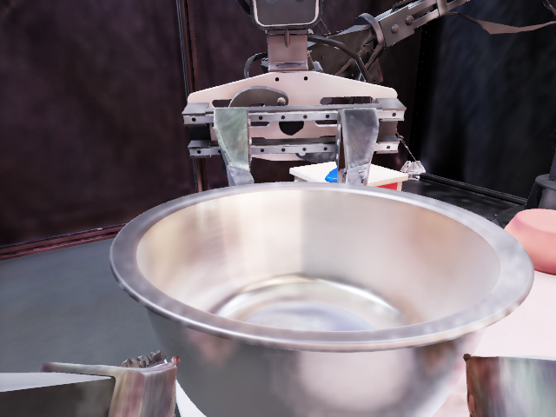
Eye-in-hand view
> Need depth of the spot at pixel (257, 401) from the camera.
7.5 centimeters
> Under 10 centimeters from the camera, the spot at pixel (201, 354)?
yes
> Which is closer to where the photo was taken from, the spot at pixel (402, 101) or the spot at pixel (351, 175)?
the spot at pixel (351, 175)
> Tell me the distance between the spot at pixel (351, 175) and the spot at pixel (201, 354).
12.6 centimeters
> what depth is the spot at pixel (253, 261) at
16.8 centimeters
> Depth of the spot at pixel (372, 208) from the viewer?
16.0 centimeters
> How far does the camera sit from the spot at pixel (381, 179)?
56.5 centimeters
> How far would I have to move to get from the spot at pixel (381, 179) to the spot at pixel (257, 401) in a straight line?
52.6 centimeters
